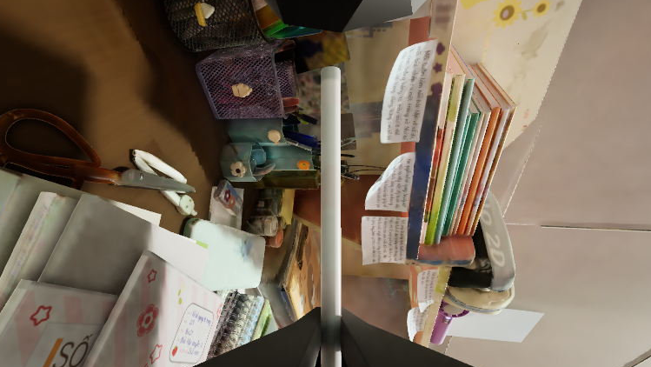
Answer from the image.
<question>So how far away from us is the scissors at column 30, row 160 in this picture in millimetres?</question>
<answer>The scissors at column 30, row 160 is at a depth of 170mm.</answer>
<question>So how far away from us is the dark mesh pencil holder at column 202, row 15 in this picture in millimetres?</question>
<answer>The dark mesh pencil holder at column 202, row 15 is at a depth of 267mm.</answer>
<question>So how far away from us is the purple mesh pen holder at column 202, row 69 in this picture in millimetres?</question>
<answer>The purple mesh pen holder at column 202, row 69 is at a depth of 325mm.</answer>
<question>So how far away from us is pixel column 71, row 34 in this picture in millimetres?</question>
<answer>Pixel column 71, row 34 is at a depth of 196mm.</answer>
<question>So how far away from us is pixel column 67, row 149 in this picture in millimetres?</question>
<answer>Pixel column 67, row 149 is at a depth of 195mm.</answer>
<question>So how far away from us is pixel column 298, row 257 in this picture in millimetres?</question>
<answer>Pixel column 298, row 257 is at a depth of 493mm.</answer>
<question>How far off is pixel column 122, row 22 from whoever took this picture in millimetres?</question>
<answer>Pixel column 122, row 22 appears at a camera distance of 234mm.</answer>
